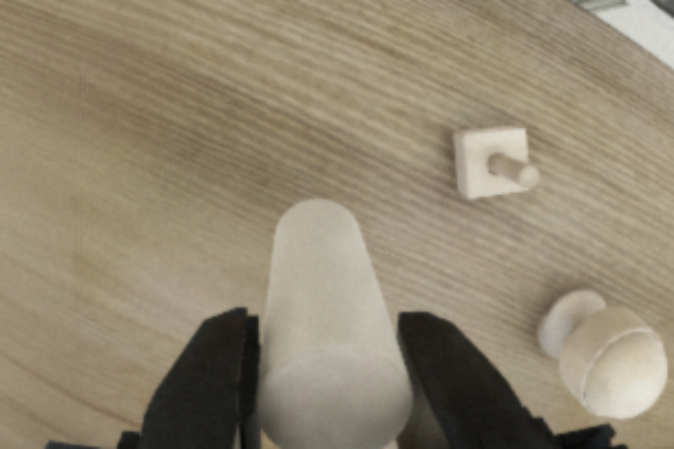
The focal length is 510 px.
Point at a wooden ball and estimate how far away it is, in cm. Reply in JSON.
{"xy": [613, 390], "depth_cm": 17.0}
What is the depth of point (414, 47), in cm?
22.3
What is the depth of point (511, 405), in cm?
7.4
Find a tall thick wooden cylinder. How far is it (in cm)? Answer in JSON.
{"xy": [321, 308], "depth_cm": 9.7}
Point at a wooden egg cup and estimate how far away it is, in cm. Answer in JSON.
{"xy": [562, 335], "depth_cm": 23.0}
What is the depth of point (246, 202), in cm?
23.7
